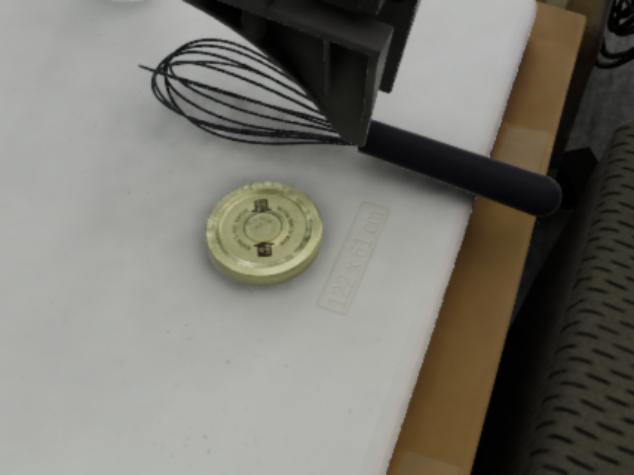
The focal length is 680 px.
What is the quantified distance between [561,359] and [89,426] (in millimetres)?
267

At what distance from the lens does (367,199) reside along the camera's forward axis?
1.322ft

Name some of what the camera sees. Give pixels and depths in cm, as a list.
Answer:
- gold jar lid (282, 242): 37.4 cm
- whisk (478, 175): 38.5 cm

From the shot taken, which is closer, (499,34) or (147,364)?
(147,364)

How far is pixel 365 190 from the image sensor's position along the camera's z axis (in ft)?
1.335

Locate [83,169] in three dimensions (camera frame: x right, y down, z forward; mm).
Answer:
(-143, -42, 421)

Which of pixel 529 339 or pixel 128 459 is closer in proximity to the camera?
pixel 128 459

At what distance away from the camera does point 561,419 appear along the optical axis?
377 mm

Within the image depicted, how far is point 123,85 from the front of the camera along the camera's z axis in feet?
1.524

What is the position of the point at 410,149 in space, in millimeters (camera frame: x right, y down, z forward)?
(54, -51, 393)

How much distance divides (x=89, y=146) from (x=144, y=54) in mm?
90

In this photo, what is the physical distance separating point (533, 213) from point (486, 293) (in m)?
0.058

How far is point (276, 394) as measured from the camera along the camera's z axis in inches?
13.16

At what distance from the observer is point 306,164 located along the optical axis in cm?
42.0

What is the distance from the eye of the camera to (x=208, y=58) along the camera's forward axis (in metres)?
0.478

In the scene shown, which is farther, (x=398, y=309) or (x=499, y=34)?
(x=499, y=34)

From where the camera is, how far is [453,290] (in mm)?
413

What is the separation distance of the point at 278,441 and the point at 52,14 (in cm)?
37.0
